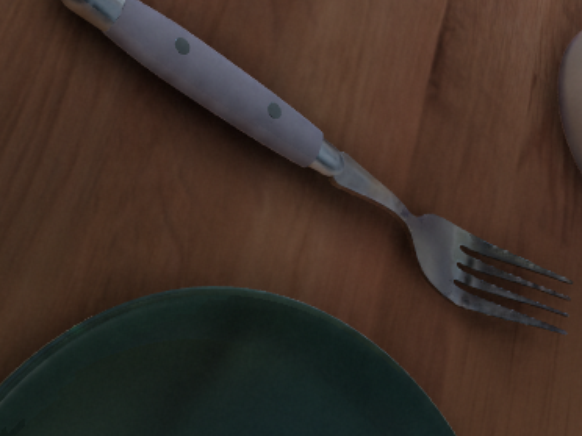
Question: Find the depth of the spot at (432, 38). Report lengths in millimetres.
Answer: 426 millimeters

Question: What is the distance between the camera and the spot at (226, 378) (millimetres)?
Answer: 313 millimeters

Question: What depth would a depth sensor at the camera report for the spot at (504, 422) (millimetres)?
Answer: 396 millimeters

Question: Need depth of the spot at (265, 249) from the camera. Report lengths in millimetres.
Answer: 346 millimeters

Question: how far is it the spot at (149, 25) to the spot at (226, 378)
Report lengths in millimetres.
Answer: 98 millimeters

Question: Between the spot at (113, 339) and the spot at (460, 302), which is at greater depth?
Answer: The spot at (460, 302)

